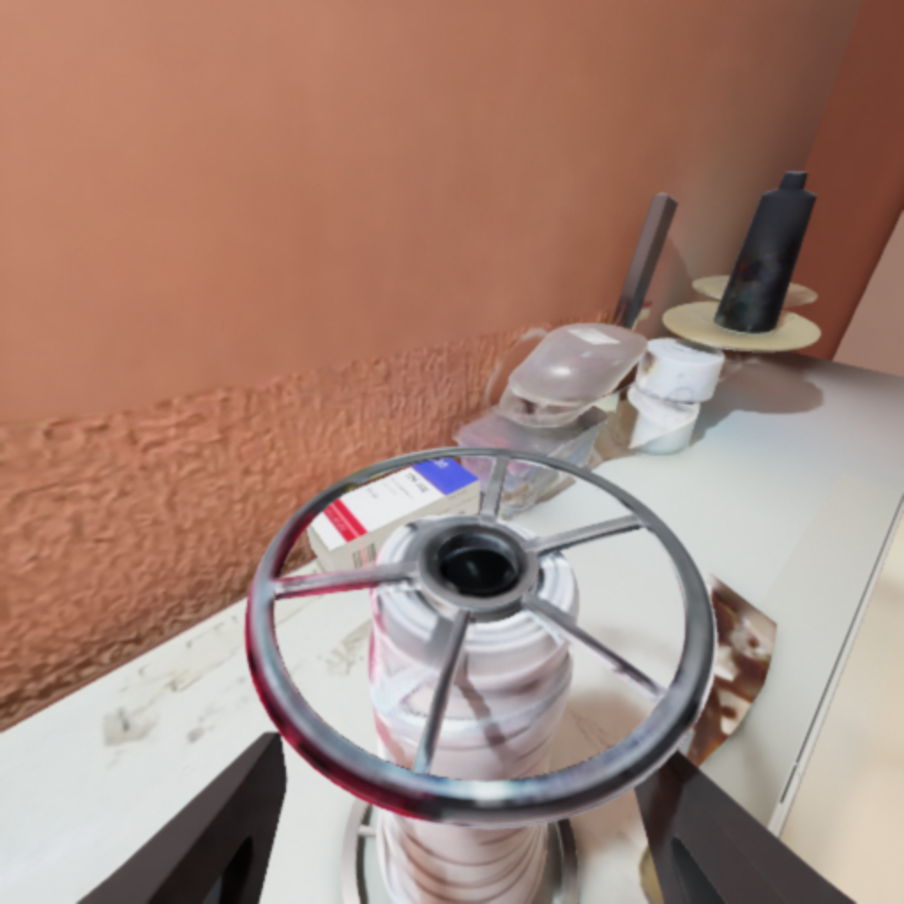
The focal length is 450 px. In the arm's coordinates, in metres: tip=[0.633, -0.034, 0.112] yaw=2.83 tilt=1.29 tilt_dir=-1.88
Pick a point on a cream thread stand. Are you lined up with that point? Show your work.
Cream thread stand: pixel (703, 329)
Where the gripper would land if it went straight down: (460, 815)
Gap right in the picture: about 0.216 m
Gap up in the picture: about 0.341 m
Picture right, in the arm's axes = (cos(yaw), sin(yaw)) = (cos(2.83), sin(2.83)) = (-0.952, 0.307)
Picture up, in the arm's axes = (-sin(yaw), cos(yaw)) = (-0.307, -0.952)
Move = gap right * picture right + gap up * picture up = 0.216 * (-0.952, 0.307) + 0.341 * (-0.307, -0.952) = (-0.310, -0.258) m
New position = tip + move = (0.633, -0.034) + (-0.310, -0.258) = (0.323, -0.292) m
Length of the move = sqrt((-0.310)^2 + (-0.258)^2) = 0.403 m
Lined up (within 0.02 m)? 0.403 >= 0.02, so no
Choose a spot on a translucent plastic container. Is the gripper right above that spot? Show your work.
Translucent plastic container: pixel (572, 362)
Where the gripper would land if it went straight down: (460, 815)
Gap right in the picture: about 0.076 m
Gap up in the picture: about 0.230 m
Picture right, in the arm's axes = (cos(yaw), sin(yaw)) = (cos(2.83), sin(2.83)) = (-0.952, 0.307)
Picture up, in the arm's axes = (-sin(yaw), cos(yaw)) = (-0.307, -0.952)
Move = gap right * picture right + gap up * picture up = 0.076 * (-0.952, 0.307) + 0.230 * (-0.307, -0.952) = (-0.143, -0.196) m
New position = tip + move = (0.633, -0.034) + (-0.143, -0.196) = (0.490, -0.230) m
Length of the move = sqrt((-0.143)^2 + (-0.196)^2) = 0.243 m
Lined up (within 0.02 m)? 0.243 >= 0.02, so no
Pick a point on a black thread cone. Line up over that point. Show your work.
Black thread cone: pixel (774, 258)
Where the gripper would land if it went straight down: (460, 815)
Gap right in the picture: about 0.244 m
Gap up in the picture: about 0.325 m
Picture right, in the arm's axes = (cos(yaw), sin(yaw)) = (cos(2.83), sin(2.83)) = (-0.952, 0.307)
Picture up, in the arm's axes = (-sin(yaw), cos(yaw)) = (-0.307, -0.952)
Move = gap right * picture right + gap up * picture up = 0.244 * (-0.952, 0.307) + 0.325 * (-0.307, -0.952) = (-0.332, -0.234) m
New position = tip + move = (0.633, -0.034) + (-0.332, -0.234) = (0.301, -0.268) m
Length of the move = sqrt((-0.332)^2 + (-0.234)^2) = 0.406 m
Lined up before the move (within 0.02 m)? 0.406 >= 0.02, so no
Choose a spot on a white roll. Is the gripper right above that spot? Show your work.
White roll: pixel (640, 421)
Where the gripper would land if it went straight down: (460, 815)
Gap right in the picture: about 0.157 m
Gap up in the picture: about 0.291 m
Picture right, in the arm's axes = (cos(yaw), sin(yaw)) = (cos(2.83), sin(2.83)) = (-0.952, 0.307)
Picture up, in the arm's axes = (-sin(yaw), cos(yaw)) = (-0.307, -0.952)
Move = gap right * picture right + gap up * picture up = 0.157 * (-0.952, 0.307) + 0.291 * (-0.307, -0.952) = (-0.239, -0.229) m
New position = tip + move = (0.633, -0.034) + (-0.239, -0.229) = (0.394, -0.263) m
Length of the move = sqrt((-0.239)^2 + (-0.229)^2) = 0.331 m
Lined up (within 0.02 m)? 0.331 >= 0.02, so no
